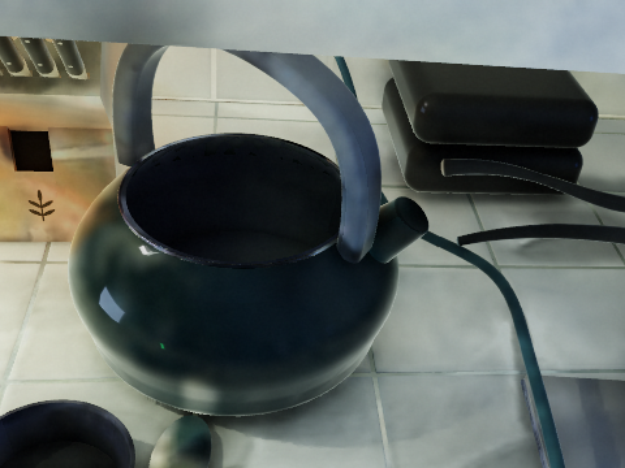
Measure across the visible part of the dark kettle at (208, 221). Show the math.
Real size ≈ 18.5 cm
Endpoints: (99, 194), (399, 271)
Size in the image = √((399 − 99)² + (271 − 194)²) = 310 px
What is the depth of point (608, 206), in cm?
61.4
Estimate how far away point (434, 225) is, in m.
0.64
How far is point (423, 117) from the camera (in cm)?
62.8
